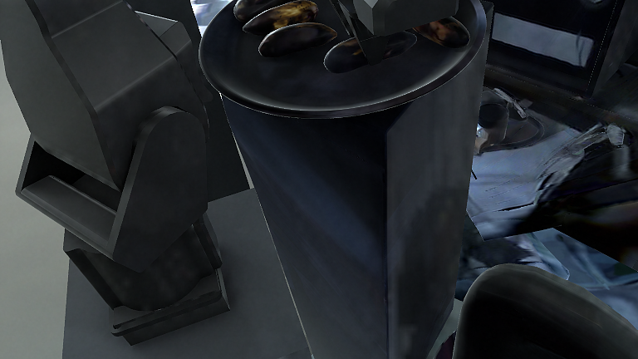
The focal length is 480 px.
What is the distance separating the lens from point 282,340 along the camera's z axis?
27.5 centimetres

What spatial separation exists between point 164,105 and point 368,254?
0.40 meters

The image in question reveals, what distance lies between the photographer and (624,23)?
1328mm

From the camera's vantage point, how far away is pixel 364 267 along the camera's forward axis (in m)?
0.60

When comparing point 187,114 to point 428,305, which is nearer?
point 187,114

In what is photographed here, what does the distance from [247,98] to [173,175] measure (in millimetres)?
235

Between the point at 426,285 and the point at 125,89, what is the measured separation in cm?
67.7

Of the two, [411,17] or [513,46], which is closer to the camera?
[411,17]

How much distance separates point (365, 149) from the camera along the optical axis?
45.1cm

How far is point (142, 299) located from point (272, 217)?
16.21 inches

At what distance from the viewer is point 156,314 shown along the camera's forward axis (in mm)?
272

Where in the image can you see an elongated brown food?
[301, 38]

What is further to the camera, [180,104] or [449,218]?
[449,218]

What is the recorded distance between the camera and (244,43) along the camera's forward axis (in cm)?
53.1

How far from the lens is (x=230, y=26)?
0.55 meters

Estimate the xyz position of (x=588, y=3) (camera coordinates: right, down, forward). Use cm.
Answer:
(76.8, -50.1, 135.9)

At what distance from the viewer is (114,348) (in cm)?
28.4

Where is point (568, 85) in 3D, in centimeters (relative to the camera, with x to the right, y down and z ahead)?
(77.0, -29.1, 147.1)
